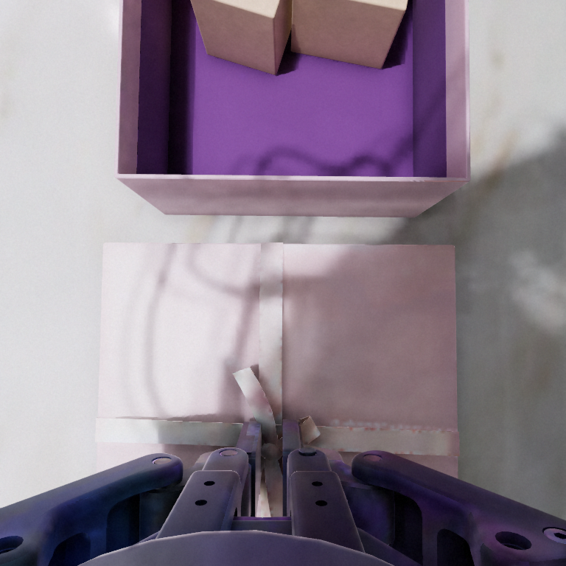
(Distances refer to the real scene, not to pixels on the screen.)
Q: distance between the spot at pixel (31, 492) and the spot at pixel (54, 288)? 11.2 centimetres.
Could you work out the distance between the spot at pixel (531, 423) and the spot at pixel (213, 525)? 21.6 centimetres.
Is the spot at pixel (213, 525) nearer to the camera than the spot at pixel (153, 7), or the other way round? The spot at pixel (213, 525).
The spot at pixel (31, 492) is less than 30 centimetres from camera, true? Reply YES or NO. YES.
